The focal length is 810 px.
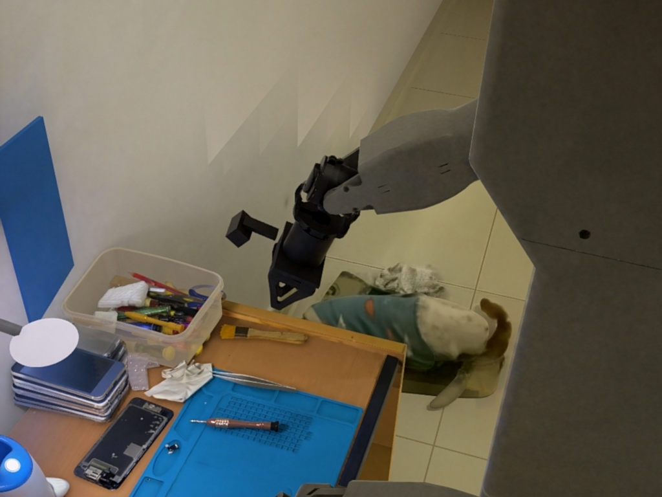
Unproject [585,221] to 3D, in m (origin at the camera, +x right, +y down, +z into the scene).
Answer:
(0.170, -0.018, 0.543)

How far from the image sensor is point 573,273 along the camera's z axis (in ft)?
1.87

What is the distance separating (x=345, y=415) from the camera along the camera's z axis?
1.08m

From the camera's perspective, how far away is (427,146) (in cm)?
93.5

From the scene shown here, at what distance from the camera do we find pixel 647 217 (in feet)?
1.73

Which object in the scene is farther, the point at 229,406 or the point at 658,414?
the point at 229,406

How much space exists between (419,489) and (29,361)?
0.43 m

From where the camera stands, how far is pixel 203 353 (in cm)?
116.0

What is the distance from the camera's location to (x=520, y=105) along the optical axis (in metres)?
0.51

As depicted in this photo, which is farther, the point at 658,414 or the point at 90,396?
the point at 90,396

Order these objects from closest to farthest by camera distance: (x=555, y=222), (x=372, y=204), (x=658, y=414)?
(x=555, y=222), (x=658, y=414), (x=372, y=204)

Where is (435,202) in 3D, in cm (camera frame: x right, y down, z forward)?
(12.5, -5.5, 97.3)

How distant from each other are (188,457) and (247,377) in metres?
0.15

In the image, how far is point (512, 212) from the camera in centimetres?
55.7

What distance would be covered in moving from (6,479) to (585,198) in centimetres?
66.8

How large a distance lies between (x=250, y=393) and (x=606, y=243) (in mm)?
659

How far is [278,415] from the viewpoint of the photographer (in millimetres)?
1072
